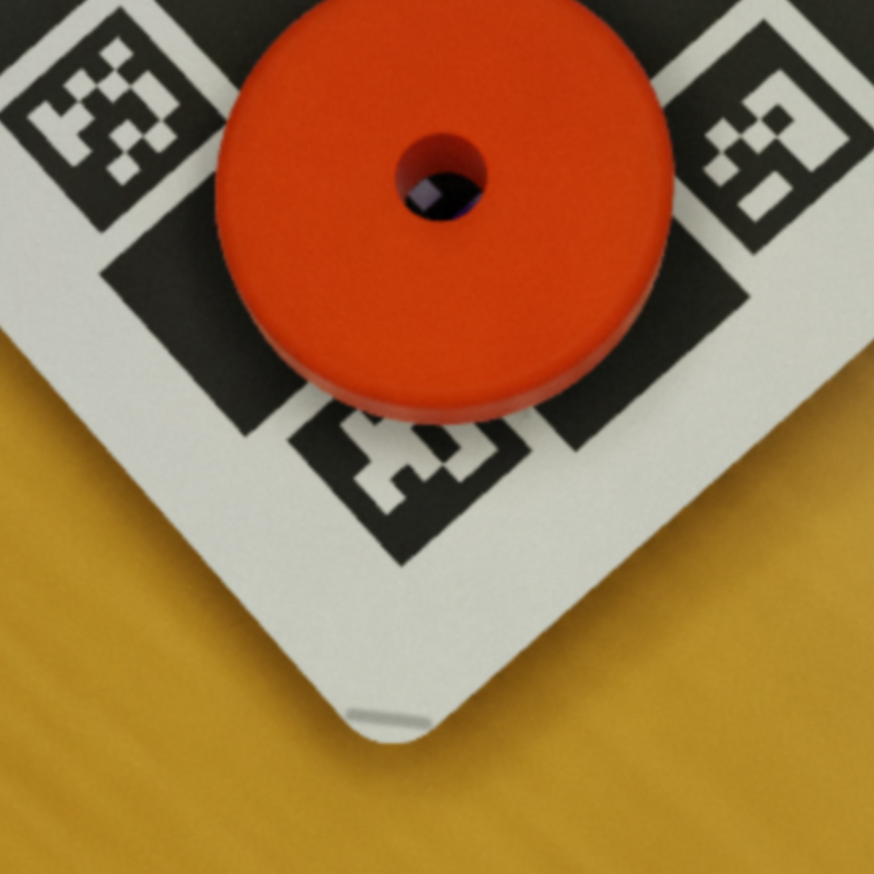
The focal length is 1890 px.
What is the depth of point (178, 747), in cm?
16.7
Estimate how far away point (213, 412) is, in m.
0.164
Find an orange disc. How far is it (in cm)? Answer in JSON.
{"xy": [480, 279], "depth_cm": 15.3}
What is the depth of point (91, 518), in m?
0.171
